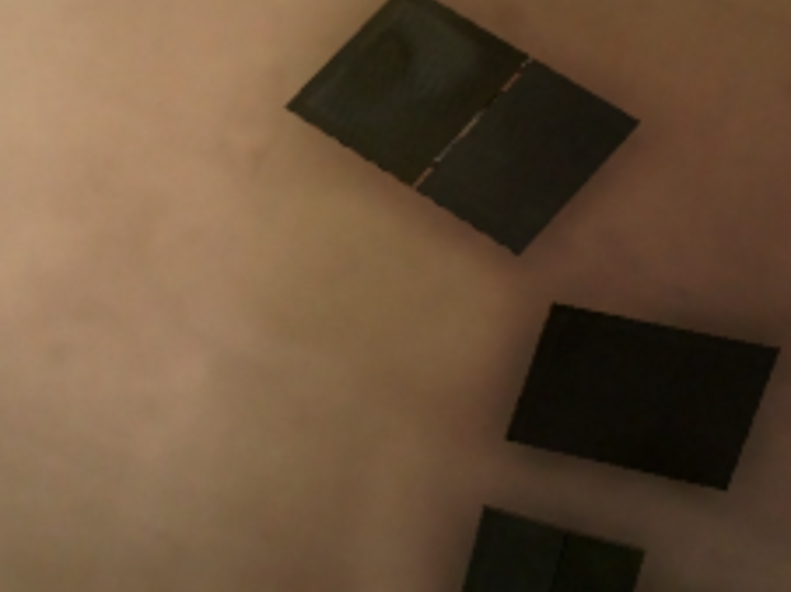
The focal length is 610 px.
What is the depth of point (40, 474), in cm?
10.9
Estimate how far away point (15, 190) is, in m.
0.104
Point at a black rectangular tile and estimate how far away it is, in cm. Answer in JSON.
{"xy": [582, 131], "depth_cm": 10.0}
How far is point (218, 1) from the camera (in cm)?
10.1
